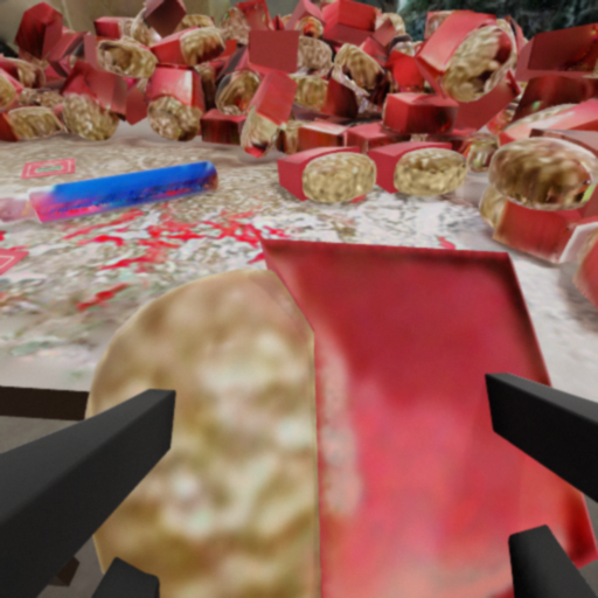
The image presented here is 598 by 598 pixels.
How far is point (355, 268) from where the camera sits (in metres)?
0.070

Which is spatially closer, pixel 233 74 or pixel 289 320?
pixel 289 320

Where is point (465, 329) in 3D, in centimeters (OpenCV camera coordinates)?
(3.1, 0.6, 6.9)

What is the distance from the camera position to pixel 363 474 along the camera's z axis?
2.38 inches

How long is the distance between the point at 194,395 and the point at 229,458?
0.012 metres

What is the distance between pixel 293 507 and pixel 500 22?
71.9 cm

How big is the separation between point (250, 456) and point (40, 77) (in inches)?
28.45

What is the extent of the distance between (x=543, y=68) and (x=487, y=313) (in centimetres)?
38.7

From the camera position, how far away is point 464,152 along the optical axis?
395 millimetres

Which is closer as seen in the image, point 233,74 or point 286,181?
point 286,181

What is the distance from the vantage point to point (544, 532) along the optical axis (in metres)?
0.062

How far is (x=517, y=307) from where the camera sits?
7.1 cm

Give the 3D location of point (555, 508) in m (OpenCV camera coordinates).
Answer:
(0.044, 0.036, 0.063)

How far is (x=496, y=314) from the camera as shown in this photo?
0.231 ft

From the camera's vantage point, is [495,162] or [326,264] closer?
[326,264]

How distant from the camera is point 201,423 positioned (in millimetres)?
64

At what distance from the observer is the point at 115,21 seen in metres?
0.718

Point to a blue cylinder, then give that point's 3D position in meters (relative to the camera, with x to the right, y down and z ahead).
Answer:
(122, 186), at (-0.146, -0.093, 0.301)
